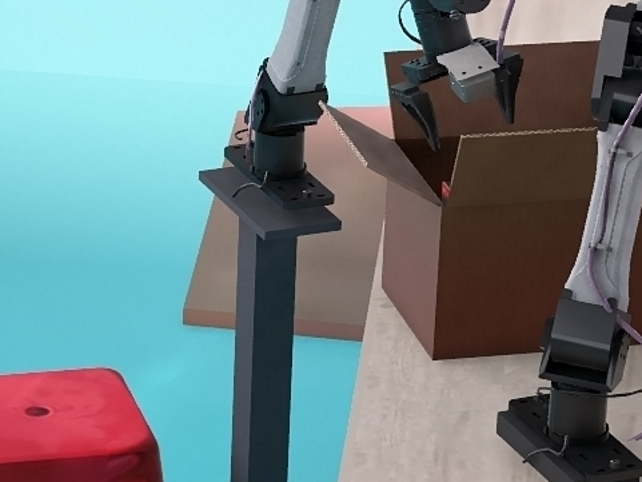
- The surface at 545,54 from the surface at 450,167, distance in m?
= 0.18
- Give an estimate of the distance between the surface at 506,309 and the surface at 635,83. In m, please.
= 0.41
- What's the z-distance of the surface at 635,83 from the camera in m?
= 4.14
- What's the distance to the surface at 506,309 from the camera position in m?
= 4.44
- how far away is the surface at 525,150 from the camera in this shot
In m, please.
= 4.34
